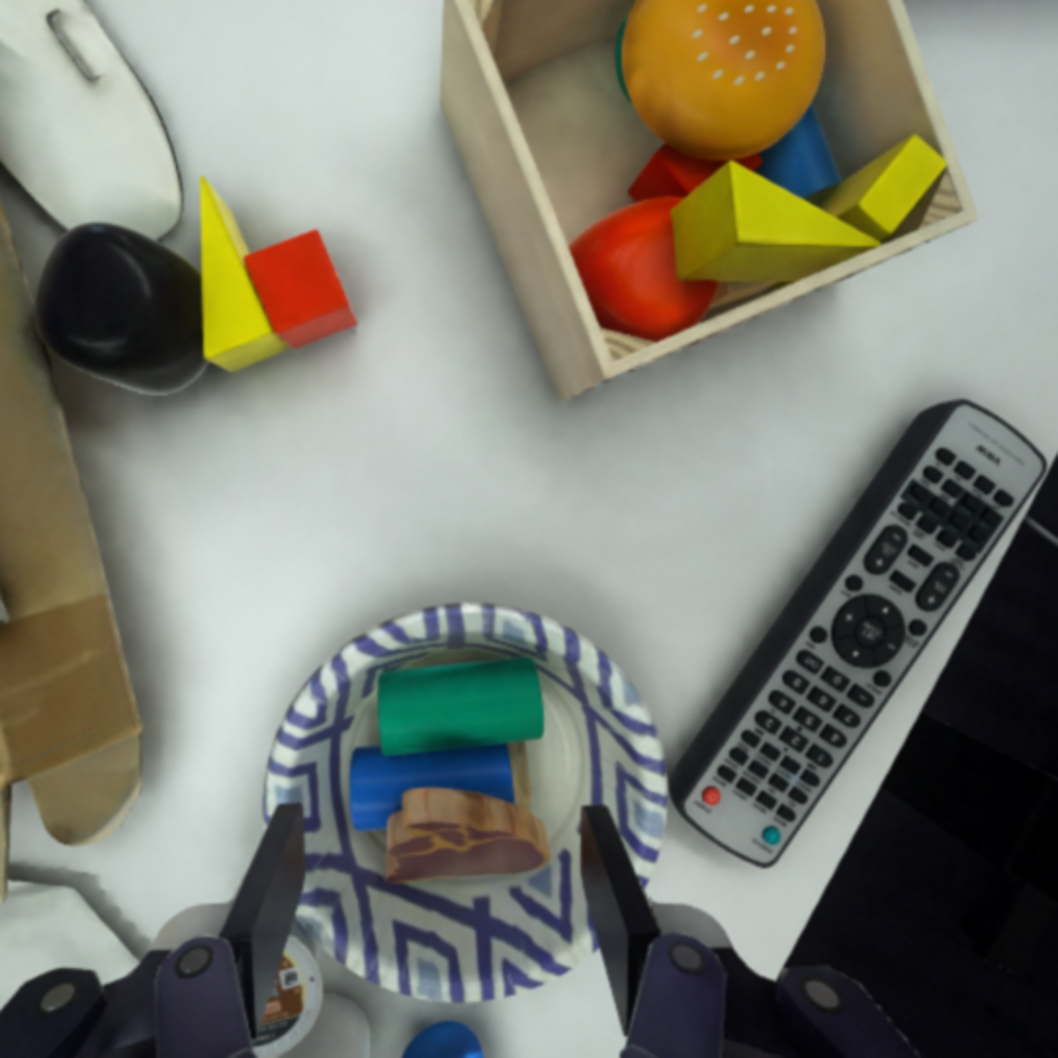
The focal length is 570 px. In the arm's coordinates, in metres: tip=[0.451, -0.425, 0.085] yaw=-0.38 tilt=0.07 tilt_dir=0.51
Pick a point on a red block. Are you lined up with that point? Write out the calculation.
Red block: pixel (311, 308)
Spot straight below the gripper: (438, 722)
Gap right in the picture ≈ -0.046 m
Gap up in the picture ≈ 0.150 m
Picture right, in the arm's axes = (cos(yaw), sin(yaw)) = (cos(-0.38), sin(-0.38)) = (0.929, -0.371)
Picture up, in the arm's axes = (-sin(yaw), cos(yaw)) = (0.371, 0.929)
Move = gap right × picture right + gap up × picture up = -0.046 × (0.929, -0.371) + 0.150 × (0.371, 0.929) = (0.013, 0.156) m
New position = tip + move = (0.451, -0.425) + (0.013, 0.156) = (0.464, -0.269) m
Length of the move = √(0.013² + 0.156²) = 0.157 m
Lined up (within 0.02 m)? 0.157 ≥ 0.02, so no
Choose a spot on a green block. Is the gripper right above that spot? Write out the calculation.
Green block: pixel (480, 691)
Spot straight below the gripper: (438, 722)
Gap right in the picture ≈ 0.014 m
Gap up in the picture ≈ 0.010 m
Picture right, in the arm's axes = (cos(yaw), sin(yaw)) = (cos(-0.38), sin(-0.38)) = (0.929, -0.371)
Picture up, in the arm's axes = (-sin(yaw), cos(yaw)) = (0.371, 0.929)
Move = gap right × picture right + gap up × picture up = 0.014 × (0.929, -0.371) + 0.010 × (0.371, 0.929) = (0.017, 0.004) m
New position = tip + move = (0.451, -0.425) + (0.017, 0.004) = (0.468, -0.421) m
Length of the move = √(0.017² + 0.004²) = 0.017 m
Lined up (within 0.02 m)? 0.017 < 0.02, so yes
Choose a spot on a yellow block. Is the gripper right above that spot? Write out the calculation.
Yellow block: pixel (231, 302)
Spot straight below the gripper: (438, 722)
Gap right in the picture ≈ -0.074 m
Gap up in the picture ≈ 0.151 m
Picture right, in the arm's axes = (cos(yaw), sin(yaw)) = (cos(-0.38), sin(-0.38)) = (0.929, -0.371)
Picture up, in the arm's axes = (-sin(yaw), cos(yaw)) = (0.371, 0.929)
Move = gap right × picture right + gap up × picture up = -0.074 × (0.929, -0.371) + 0.151 × (0.371, 0.929) = (-0.013, 0.168) m
New position = tip + move = (0.451, -0.425) + (-0.013, 0.168) = (0.438, -0.257) m
Length of the move = √((-0.013)² + 0.168²) = 0.169 m
Lined up (within 0.02 m)? 0.169 ≥ 0.02, so no
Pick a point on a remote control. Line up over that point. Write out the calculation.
Remote control: pixel (939, 530)
Spot straight below the gripper: (438, 722)
Gap right in the picture ≈ 0.202 m
Gap up in the picture ≈ 0.067 m
Picture right, in the arm's axes = (cos(yaw), sin(yaw)) = (cos(-0.38), sin(-0.38)) = (0.929, -0.371)
Picture up, in the arm's axes = (-sin(yaw), cos(yaw)) = (0.371, 0.929)
Move = gap right × picture right + gap up × picture up = 0.202 × (0.929, -0.371) + 0.067 × (0.371, 0.929) = (0.213, -0.013) m
New position = tip + move = (0.451, -0.425) + (0.213, -0.013) = (0.664, -0.438) m
Length of the move = √(0.213² + (-0.013)²) = 0.213 m
Lined up to begin with (within 0.02 m)? 0.213 ≥ 0.02, so no
